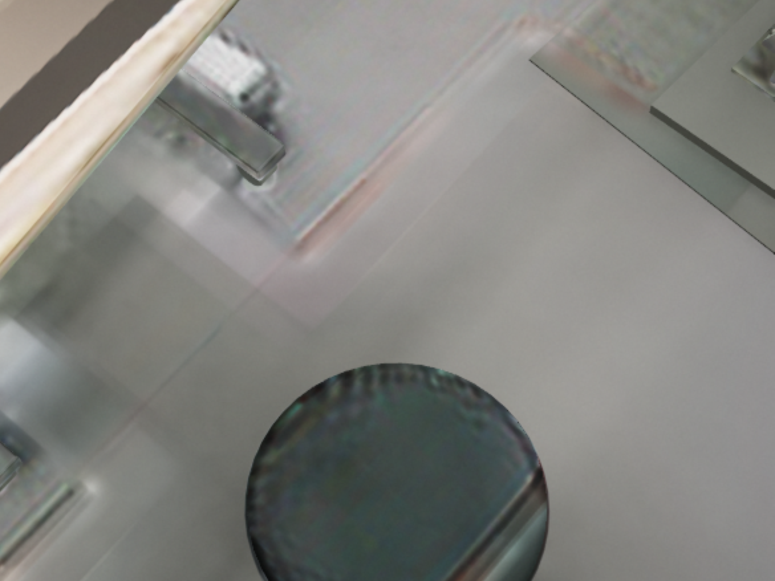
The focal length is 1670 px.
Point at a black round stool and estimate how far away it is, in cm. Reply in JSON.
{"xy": [414, 459], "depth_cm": 172.7}
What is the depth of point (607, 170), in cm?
232.8
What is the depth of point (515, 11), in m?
2.445
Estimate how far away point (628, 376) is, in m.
2.203
